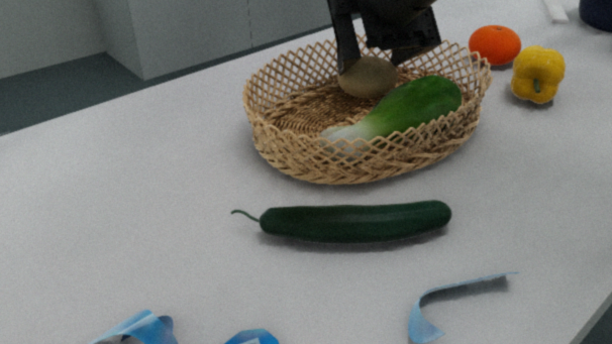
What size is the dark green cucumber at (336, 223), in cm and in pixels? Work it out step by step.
Real size ≈ 16.3 cm
Edges: (261, 227), (450, 219)
Apparent size = √((450 − 261)² + (227 − 219)²) = 189 px
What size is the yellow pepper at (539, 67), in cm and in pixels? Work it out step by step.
Real size ≈ 7.2 cm
Edges: (531, 100), (544, 48)
Apparent size = √((544 − 531)² + (100 − 48)²) = 54 px
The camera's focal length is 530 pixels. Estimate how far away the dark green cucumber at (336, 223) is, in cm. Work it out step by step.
Distance from the camera = focal length × real size / apparent size = 530 × 16.3 / 189 = 45.7 cm
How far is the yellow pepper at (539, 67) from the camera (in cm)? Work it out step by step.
Distance from the camera = focal length × real size / apparent size = 530 × 7.2 / 54 = 70.7 cm
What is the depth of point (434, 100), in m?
0.569
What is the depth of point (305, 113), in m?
0.641
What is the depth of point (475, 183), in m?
0.537
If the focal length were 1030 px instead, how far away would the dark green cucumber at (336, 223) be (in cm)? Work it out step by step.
Distance from the camera = focal length × real size / apparent size = 1030 × 16.3 / 189 = 88.8 cm
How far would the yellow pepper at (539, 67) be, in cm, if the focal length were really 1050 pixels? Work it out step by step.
Distance from the camera = focal length × real size / apparent size = 1050 × 7.2 / 54 = 140.0 cm
